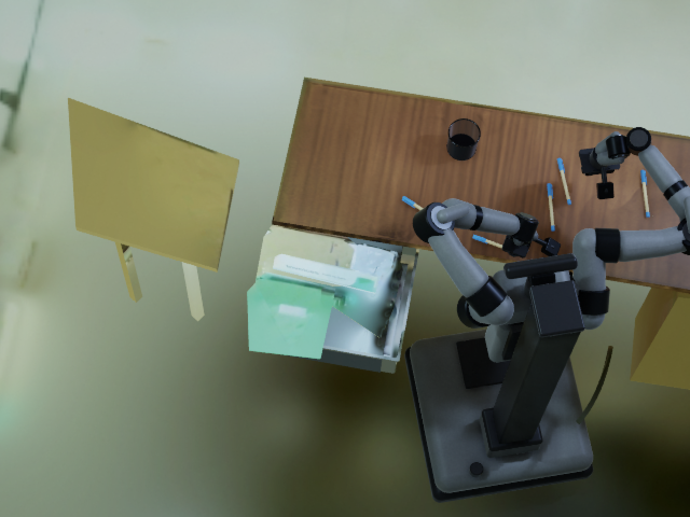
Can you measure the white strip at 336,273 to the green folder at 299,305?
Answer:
Roughly 0.13 m
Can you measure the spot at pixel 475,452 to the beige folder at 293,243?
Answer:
Roughly 0.87 m
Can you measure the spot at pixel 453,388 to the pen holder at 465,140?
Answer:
Roughly 0.78 m
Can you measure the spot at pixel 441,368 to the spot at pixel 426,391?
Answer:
Roughly 0.08 m
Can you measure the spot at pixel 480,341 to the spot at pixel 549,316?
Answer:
Roughly 1.07 m
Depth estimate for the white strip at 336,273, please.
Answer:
Roughly 4.50 m
